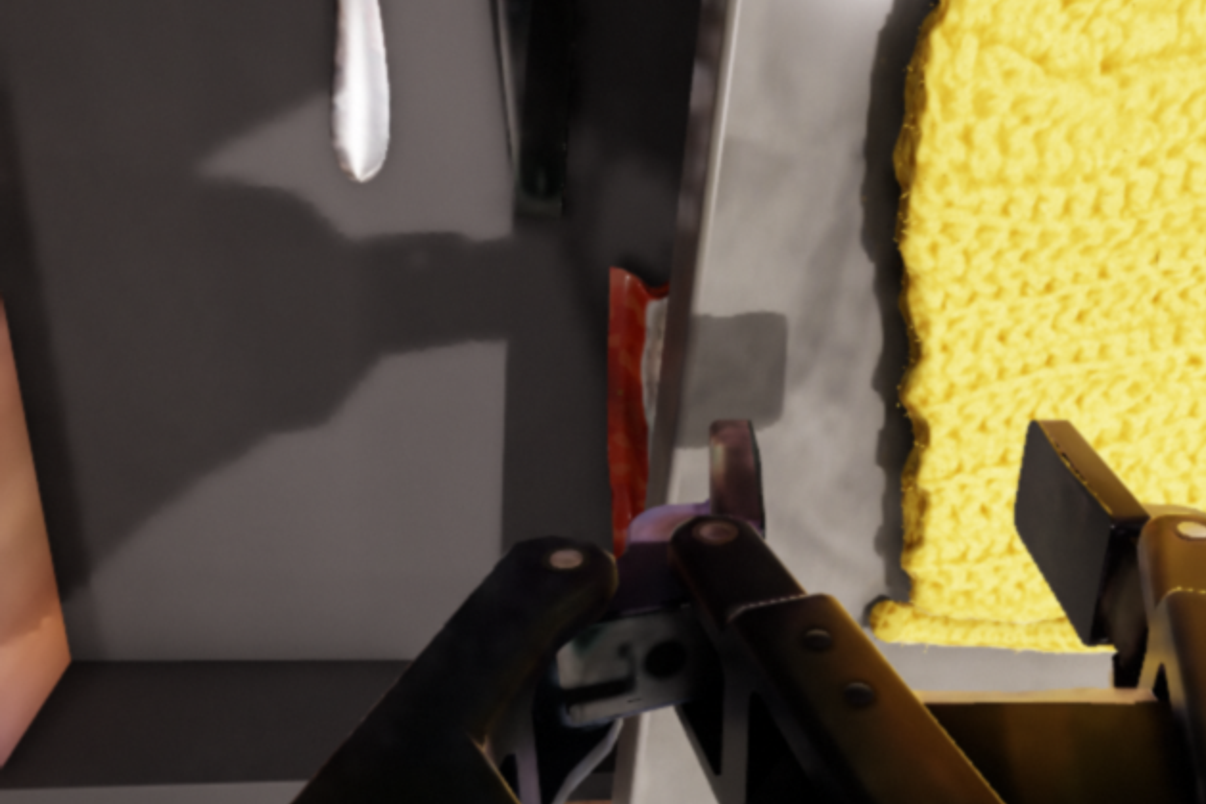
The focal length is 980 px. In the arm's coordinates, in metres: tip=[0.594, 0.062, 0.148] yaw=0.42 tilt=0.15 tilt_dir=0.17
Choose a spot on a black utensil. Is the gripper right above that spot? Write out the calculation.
Black utensil: at (533, 45)
Going straight down, the gripper lands at: (785, 313)
Offset right in the image: about -0.058 m
Offset up in the image: about 0.051 m
Image right, in the arm's axes = (cos(yaw), sin(yaw)) = (cos(0.42), sin(0.42)) = (0.913, 0.408)
Image up, in the arm's axes = (-sin(yaw), cos(yaw)) = (-0.408, 0.913)
Move = offset right * image right + offset up * image up = -0.058 * (0.913, 0.408) + 0.051 * (-0.408, 0.913) = (-0.074, 0.023) m
Goal = tip + move = (0.594, 0.062) + (-0.074, 0.023) = (0.520, 0.085) m
Distance to move = sqrt((-0.074)^2 + 0.023^2) = 0.077 m
Lined up (within 0.02 m)? 0.077 >= 0.02, so no
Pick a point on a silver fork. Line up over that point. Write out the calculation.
Silver fork: at (361, 139)
Going straight down, the gripper lands at: (785, 313)
Offset right in the image: about -0.116 m
Offset up in the image: about 0.021 m
Image right, in the arm's axes = (cos(yaw), sin(yaw)) = (cos(0.42), sin(0.42)) = (0.913, 0.408)
Image up, in the arm's axes = (-sin(yaw), cos(yaw)) = (-0.408, 0.913)
Move = offset right * image right + offset up * image up = -0.116 * (0.913, 0.408) + 0.021 * (-0.408, 0.913) = (-0.114, -0.028) m
Goal = tip + move = (0.594, 0.062) + (-0.114, -0.028) = (0.480, 0.034) m
Distance to move = sqrt((-0.114)^2 + (-0.028)^2) = 0.117 m
Lined up before the move (within 0.02 m)? 0.117 >= 0.02, so no
